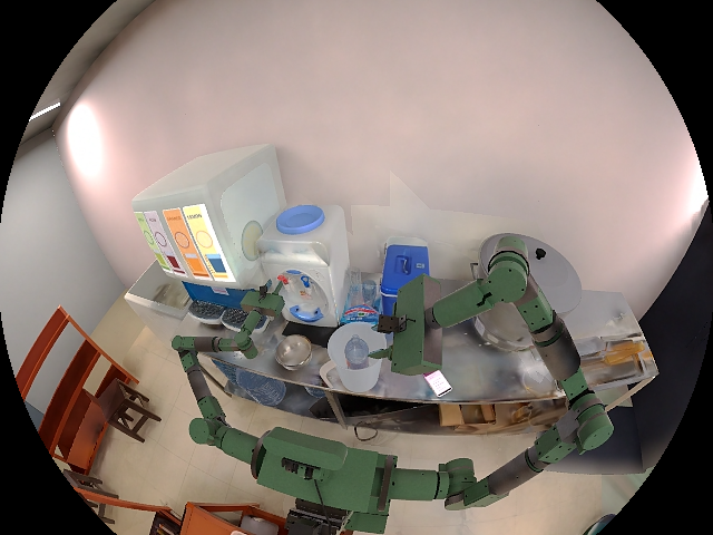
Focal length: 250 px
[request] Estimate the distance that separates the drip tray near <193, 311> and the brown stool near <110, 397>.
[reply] 51.2 in
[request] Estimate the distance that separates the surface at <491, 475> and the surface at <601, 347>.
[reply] 42.1 in
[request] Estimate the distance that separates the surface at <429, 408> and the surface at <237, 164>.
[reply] 69.3 in
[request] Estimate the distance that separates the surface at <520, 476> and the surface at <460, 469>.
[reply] 8.5 in
